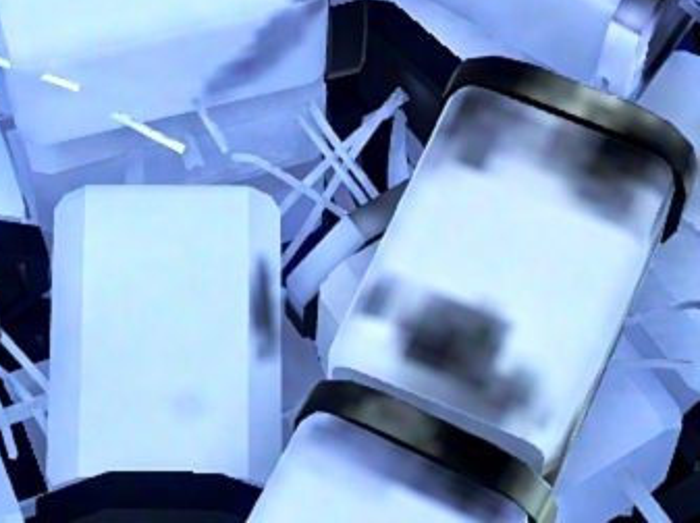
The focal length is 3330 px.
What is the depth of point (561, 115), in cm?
37.0
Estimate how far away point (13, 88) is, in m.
0.39
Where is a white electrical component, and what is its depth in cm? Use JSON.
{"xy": [559, 245], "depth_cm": 36.3}
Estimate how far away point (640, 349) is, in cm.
39.3
